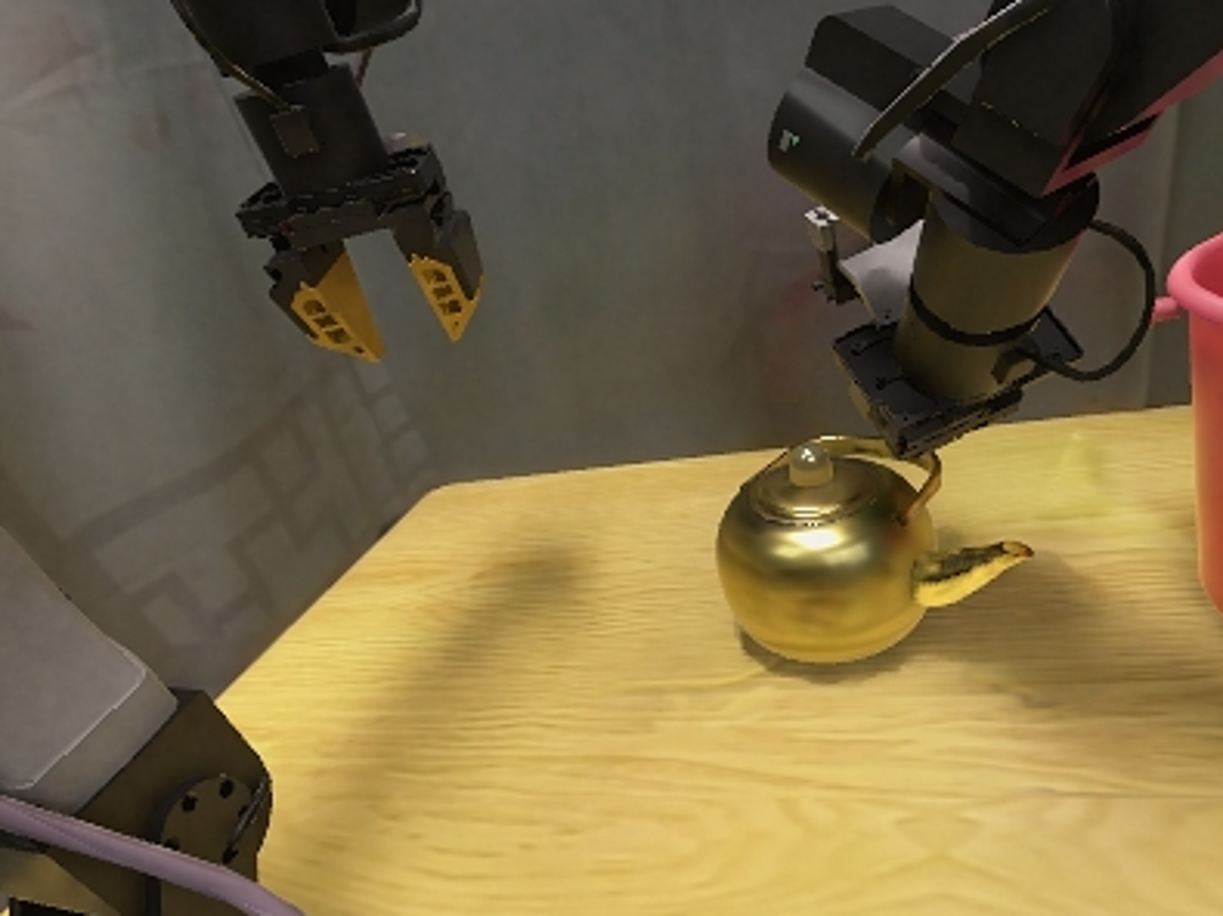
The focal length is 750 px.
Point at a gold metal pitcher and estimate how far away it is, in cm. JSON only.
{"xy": [797, 611], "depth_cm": 40.3}
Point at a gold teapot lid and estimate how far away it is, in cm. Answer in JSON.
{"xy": [781, 496], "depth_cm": 42.4}
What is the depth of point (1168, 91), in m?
0.204
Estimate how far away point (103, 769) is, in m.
0.236
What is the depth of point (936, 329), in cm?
31.7
